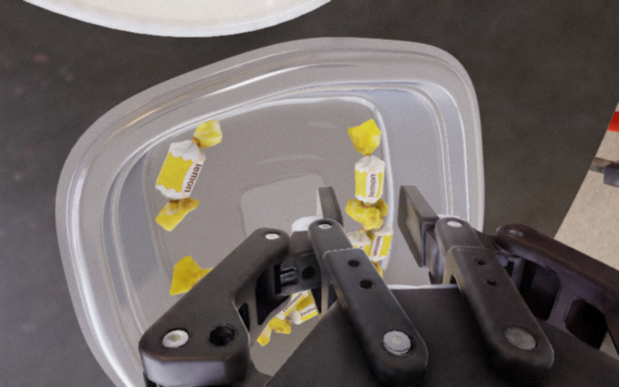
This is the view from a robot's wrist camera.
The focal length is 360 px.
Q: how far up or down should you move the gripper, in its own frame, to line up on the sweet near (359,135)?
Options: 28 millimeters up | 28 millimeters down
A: 28 millimeters up
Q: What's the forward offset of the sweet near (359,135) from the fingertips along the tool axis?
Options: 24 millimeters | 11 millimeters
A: 24 millimeters
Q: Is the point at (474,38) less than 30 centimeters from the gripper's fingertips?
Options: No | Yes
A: Yes
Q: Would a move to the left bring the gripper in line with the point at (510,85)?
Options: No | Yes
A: No
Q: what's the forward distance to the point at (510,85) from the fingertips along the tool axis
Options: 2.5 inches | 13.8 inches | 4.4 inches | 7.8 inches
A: 2.5 inches
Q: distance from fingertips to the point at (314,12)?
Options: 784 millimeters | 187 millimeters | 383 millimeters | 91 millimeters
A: 91 millimeters
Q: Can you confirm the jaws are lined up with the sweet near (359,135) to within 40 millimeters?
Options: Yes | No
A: Yes
